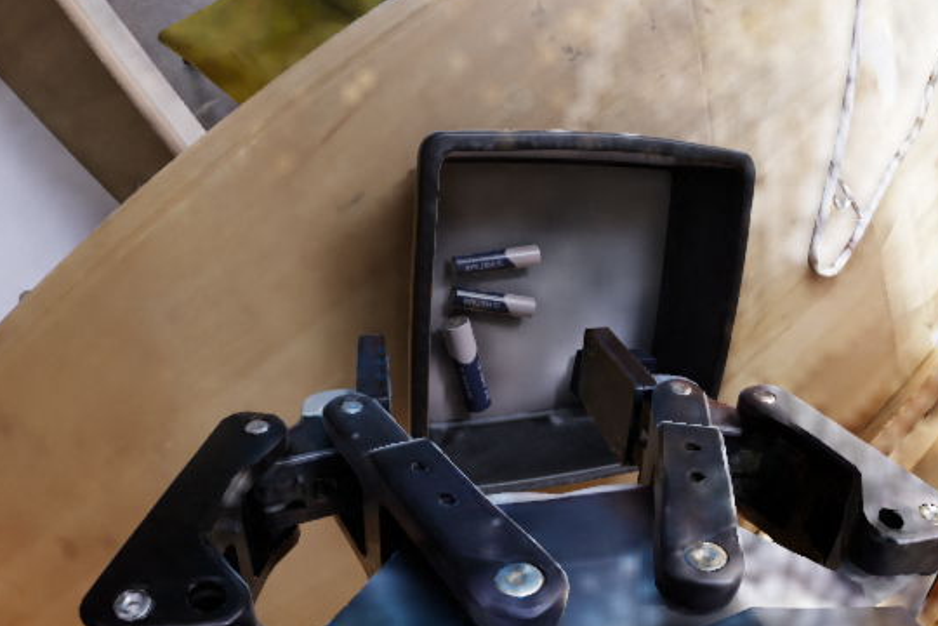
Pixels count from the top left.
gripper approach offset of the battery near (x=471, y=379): 12.2 centimeters.
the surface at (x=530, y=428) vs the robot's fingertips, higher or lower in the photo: Lower.
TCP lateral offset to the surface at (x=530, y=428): 5.3 centimeters right.
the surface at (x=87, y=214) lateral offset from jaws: 23.0 centimeters left.
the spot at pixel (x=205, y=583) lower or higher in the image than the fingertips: Lower.
